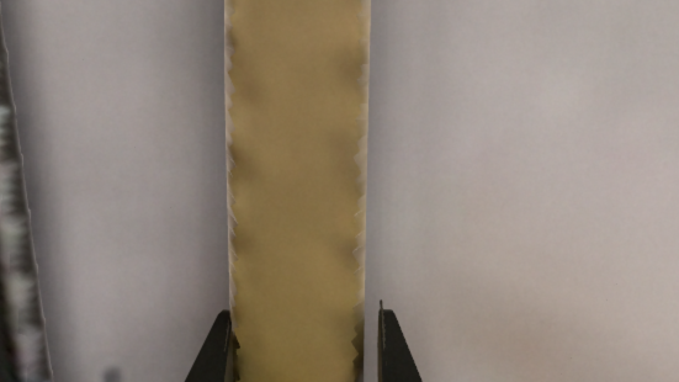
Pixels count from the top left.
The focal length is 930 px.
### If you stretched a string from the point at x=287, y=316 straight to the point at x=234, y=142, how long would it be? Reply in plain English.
That's roughly 0.8 inches.

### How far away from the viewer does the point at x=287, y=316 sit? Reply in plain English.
It's roughly 3.9 inches from the lens.

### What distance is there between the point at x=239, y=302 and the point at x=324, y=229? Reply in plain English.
It comes to 0.5 inches.

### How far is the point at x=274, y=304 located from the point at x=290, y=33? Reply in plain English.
Looks like 1.1 inches.

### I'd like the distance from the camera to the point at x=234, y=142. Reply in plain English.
Maybe 3.7 inches.

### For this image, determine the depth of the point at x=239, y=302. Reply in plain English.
It's 3.9 inches away.

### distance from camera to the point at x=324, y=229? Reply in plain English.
3.8 inches or so.

